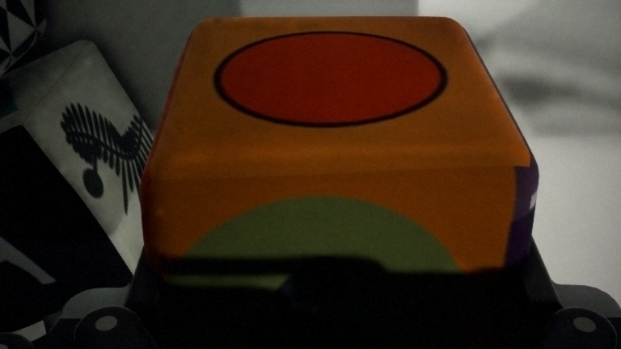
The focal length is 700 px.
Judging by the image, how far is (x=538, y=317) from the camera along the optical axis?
0.136 metres

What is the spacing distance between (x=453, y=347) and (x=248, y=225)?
2.14 inches

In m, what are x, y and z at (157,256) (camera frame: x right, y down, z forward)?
(-0.031, 0.016, 0.141)

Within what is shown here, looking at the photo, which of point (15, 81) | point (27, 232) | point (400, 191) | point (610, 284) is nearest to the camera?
point (400, 191)

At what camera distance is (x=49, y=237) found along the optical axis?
0.806 ft

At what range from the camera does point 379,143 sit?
13.4 cm

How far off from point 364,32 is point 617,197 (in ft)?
0.689

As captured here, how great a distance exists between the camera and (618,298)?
36.6cm

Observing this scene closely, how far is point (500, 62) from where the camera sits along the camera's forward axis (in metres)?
0.296

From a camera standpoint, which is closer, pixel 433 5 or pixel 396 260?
pixel 396 260

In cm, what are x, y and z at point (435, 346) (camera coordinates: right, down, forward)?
(2.7, 3.7, 15.2)

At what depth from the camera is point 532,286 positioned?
0.139m

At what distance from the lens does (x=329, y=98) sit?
148 mm

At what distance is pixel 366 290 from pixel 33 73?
7.25 inches

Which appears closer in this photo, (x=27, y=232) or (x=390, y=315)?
(x=390, y=315)

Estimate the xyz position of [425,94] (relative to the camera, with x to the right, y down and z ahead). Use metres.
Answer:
(0.024, -0.017, 0.149)

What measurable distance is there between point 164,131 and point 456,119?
0.059m

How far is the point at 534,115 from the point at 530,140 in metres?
0.013

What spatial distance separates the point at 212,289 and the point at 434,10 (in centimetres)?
18.1

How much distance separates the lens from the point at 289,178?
0.132 metres

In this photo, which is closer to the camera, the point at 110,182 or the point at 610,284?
the point at 110,182

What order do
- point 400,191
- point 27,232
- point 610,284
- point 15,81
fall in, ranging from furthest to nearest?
point 610,284, point 15,81, point 27,232, point 400,191

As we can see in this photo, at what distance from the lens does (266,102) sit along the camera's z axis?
0.147 m
